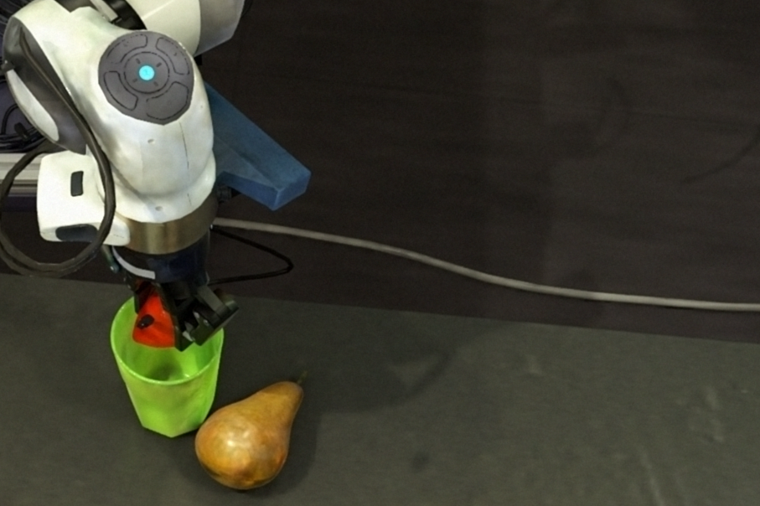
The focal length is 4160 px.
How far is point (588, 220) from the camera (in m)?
4.44
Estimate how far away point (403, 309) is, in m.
4.39
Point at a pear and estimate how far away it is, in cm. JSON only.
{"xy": [244, 441], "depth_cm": 320.9}
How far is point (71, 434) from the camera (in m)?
3.28
